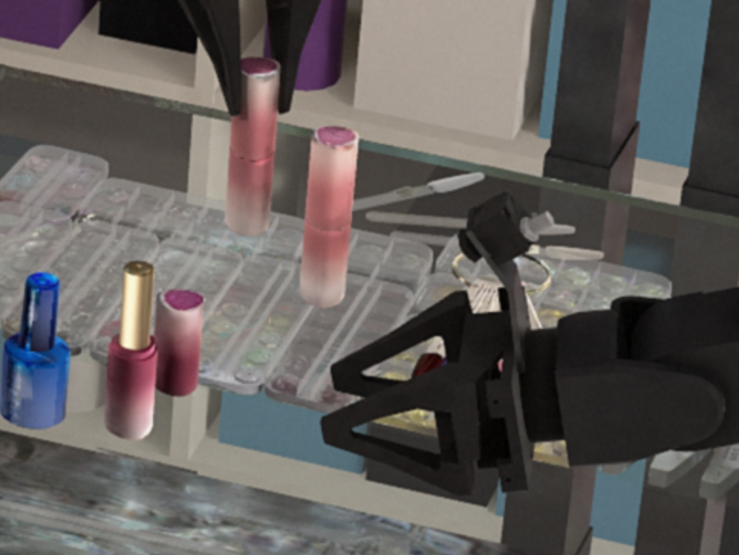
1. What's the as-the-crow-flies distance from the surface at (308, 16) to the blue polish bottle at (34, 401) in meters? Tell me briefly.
Around 0.28 meters.
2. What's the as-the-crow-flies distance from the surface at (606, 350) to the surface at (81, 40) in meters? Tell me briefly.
Around 1.88 meters.
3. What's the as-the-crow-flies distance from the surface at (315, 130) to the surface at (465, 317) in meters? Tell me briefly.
Around 0.18 meters.
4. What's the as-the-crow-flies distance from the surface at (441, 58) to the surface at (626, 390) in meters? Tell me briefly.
Around 1.73 meters.
